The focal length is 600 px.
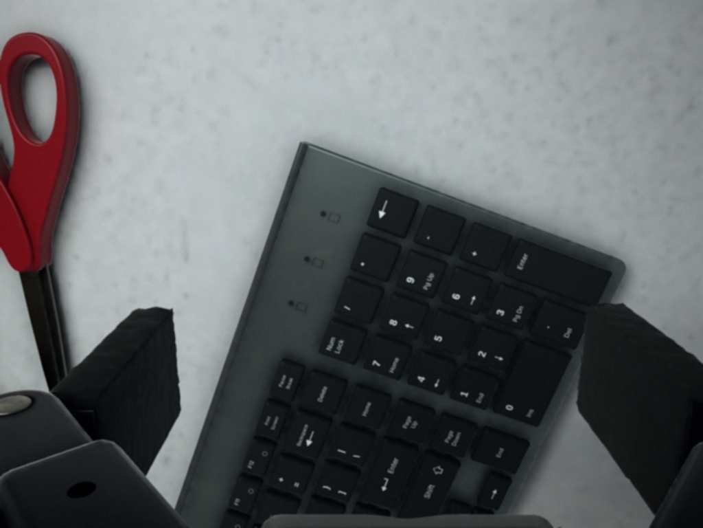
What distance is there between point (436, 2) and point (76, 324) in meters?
0.21

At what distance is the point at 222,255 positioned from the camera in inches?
10.26

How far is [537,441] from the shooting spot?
25.7 centimetres

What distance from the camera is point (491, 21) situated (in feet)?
0.76

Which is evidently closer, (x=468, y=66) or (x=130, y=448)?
(x=130, y=448)

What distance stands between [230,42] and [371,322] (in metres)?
0.13

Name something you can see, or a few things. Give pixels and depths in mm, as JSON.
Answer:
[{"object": "red scissors", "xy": [33, 177], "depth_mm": 250}]

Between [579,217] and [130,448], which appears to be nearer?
[130,448]

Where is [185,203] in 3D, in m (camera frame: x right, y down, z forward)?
(-0.071, -0.026, 0.258)

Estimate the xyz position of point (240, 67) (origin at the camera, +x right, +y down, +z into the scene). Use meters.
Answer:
(-0.045, -0.079, 0.244)

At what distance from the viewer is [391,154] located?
0.25 metres

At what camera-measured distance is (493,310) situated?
24.0 centimetres

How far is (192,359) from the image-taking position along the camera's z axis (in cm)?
27.2

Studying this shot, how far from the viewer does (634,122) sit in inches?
9.28

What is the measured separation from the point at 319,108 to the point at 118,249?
10.7cm

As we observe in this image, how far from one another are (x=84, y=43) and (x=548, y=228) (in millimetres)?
205

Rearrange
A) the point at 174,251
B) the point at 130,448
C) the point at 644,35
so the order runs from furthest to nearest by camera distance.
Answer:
the point at 174,251 > the point at 644,35 > the point at 130,448

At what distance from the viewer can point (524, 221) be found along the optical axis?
0.25m
